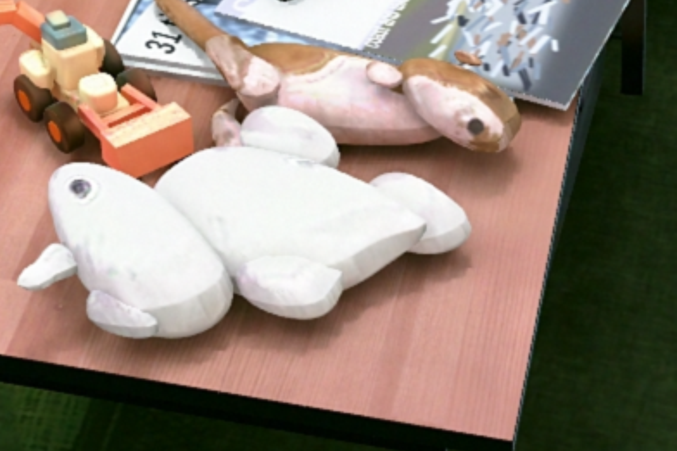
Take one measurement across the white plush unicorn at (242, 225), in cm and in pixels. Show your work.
True size ~ 24.8 cm
Endpoints: (26, 289), (413, 176)
Size in the image = sqrt((413 - 26)**2 + (289 - 176)**2) = 403 px
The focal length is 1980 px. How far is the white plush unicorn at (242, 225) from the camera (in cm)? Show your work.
Depth = focal length * true size / size in the image = 1980 * 24.8 / 403 = 121.8 cm
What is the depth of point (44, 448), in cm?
172.4
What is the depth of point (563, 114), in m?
1.324
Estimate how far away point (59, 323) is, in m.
1.198
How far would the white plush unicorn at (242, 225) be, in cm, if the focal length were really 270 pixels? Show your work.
Depth = focal length * true size / size in the image = 270 * 24.8 / 403 = 16.6 cm
